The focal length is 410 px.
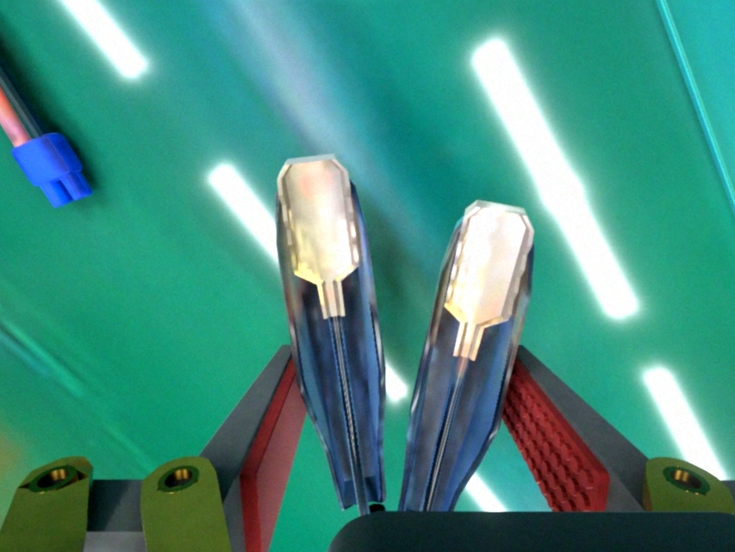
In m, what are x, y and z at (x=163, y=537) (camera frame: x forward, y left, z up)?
(0.054, 0.027, -0.034)

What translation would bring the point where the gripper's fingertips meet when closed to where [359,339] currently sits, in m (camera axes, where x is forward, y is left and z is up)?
(0.001, 0.013, 0.011)

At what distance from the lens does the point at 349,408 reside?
0.426 feet

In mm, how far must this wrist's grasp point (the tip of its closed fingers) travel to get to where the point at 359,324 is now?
21

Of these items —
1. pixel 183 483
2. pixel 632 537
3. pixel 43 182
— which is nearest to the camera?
pixel 632 537

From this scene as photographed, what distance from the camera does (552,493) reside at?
0.297 feet

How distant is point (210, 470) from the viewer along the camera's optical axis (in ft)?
0.217

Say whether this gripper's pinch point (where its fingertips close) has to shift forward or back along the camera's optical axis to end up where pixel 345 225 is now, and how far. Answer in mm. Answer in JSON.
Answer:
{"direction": "back", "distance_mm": 27}

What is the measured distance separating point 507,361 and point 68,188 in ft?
0.568

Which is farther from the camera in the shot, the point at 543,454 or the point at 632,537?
the point at 543,454

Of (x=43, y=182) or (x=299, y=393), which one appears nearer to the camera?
(x=299, y=393)

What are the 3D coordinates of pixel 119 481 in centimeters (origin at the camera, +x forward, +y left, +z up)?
(7.0, 4.2, -3.5)

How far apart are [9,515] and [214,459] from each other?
1.12 inches

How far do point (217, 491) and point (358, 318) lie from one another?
0.074 m

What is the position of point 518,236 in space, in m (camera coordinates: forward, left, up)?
(0.101, -0.038, 0.010)

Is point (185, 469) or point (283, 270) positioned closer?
point (185, 469)

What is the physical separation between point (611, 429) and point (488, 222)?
0.171ft

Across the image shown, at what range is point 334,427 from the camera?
0.148 meters

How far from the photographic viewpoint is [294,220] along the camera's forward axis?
104 millimetres

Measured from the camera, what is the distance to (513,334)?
10.3 centimetres

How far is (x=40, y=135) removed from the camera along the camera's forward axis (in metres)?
0.154

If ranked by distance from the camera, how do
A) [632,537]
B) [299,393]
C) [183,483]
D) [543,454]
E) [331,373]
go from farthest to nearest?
[331,373] → [299,393] → [543,454] → [183,483] → [632,537]

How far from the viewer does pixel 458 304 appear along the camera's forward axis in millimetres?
112

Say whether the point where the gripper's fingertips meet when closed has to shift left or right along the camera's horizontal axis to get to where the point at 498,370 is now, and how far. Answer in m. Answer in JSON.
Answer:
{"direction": "right", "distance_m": 0.025}

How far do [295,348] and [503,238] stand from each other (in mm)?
59

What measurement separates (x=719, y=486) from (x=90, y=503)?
9.7cm

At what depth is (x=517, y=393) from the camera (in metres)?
0.113
